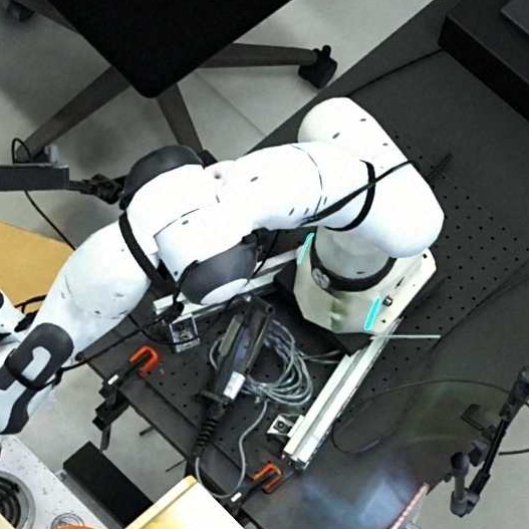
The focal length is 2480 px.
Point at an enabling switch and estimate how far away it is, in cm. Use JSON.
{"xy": [249, 328], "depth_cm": 369.8}
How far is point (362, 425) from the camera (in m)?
3.73
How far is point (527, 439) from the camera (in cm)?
451.8
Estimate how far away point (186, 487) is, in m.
3.32
